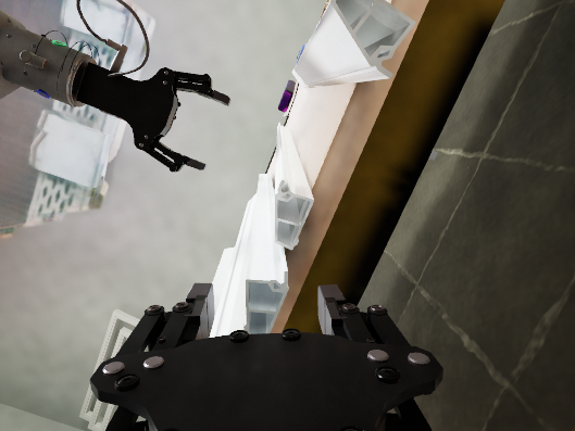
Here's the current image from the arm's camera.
1. depth from camera for the profile at (292,191)
18.9 cm
2. Find the real distance, not the image one, between the point at (404,343) and the profile at (292,191).
9.1 cm
3. Quick one: how much further out is the point at (158,347) than the point at (364,410)?
3.0 cm
4. Tell me how far into the scene the point at (192,423) sits, measured from the camera.
8.1 cm
5. Report the depth value at the point at (363,161).
22.9 cm
6. How far off is the point at (408,130) from whoever took this picture?
22.7 cm
